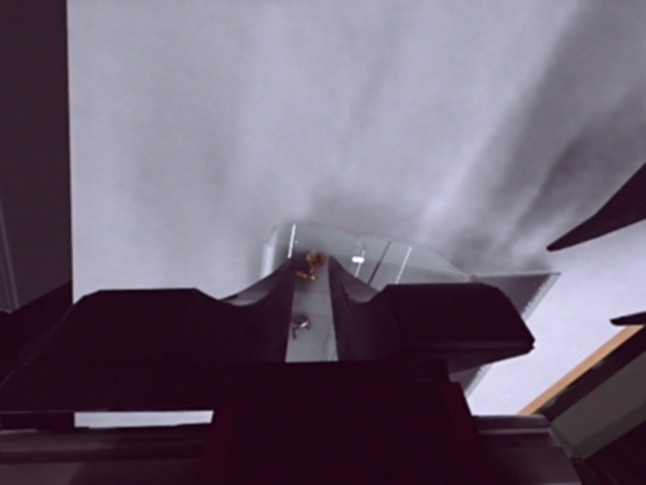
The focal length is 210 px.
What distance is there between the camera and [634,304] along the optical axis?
0.208 meters

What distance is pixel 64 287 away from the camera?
0.327m

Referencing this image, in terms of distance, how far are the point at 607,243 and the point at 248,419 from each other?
0.295 meters

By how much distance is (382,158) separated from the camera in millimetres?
139

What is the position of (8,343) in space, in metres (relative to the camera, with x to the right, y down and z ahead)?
(-0.373, 0.119, 0.246)

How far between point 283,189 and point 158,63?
9.1cm

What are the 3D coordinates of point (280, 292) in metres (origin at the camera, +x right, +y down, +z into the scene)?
(-0.020, 0.024, 0.098)

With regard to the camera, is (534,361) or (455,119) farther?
(534,361)

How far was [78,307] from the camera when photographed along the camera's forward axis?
3.2cm

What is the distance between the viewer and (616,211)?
10.2cm

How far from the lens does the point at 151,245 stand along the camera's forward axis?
152 mm

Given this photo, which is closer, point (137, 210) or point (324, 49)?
point (324, 49)

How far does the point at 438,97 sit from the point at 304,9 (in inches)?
3.49

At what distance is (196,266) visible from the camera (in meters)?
0.161

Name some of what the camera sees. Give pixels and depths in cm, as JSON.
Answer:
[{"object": "bronze cufflink", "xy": [312, 259], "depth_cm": 14.7}]

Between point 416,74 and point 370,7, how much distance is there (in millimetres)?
41

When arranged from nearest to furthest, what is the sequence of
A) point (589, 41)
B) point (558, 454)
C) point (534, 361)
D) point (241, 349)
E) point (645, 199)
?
point (558, 454) → point (241, 349) → point (645, 199) → point (589, 41) → point (534, 361)

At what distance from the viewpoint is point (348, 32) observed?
11.2 centimetres
